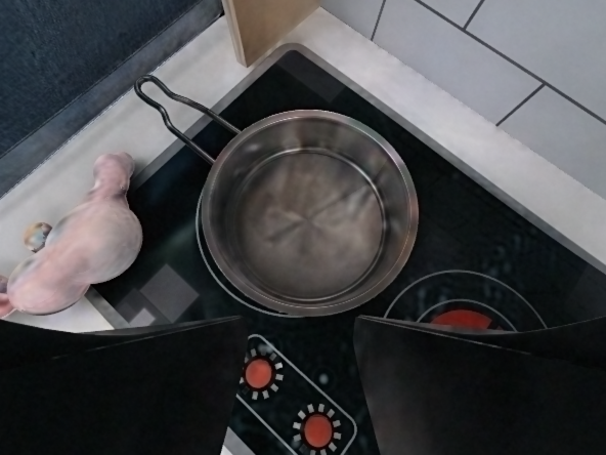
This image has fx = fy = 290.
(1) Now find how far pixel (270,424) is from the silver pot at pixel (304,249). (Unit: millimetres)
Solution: about 83 mm
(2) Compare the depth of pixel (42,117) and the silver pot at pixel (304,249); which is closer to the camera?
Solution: the silver pot at pixel (304,249)
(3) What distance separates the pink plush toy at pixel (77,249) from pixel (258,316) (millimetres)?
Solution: about 84 mm
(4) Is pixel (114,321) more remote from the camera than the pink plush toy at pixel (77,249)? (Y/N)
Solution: Y
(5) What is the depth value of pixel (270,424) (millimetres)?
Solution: about 131 mm
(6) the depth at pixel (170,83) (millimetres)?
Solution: about 182 mm
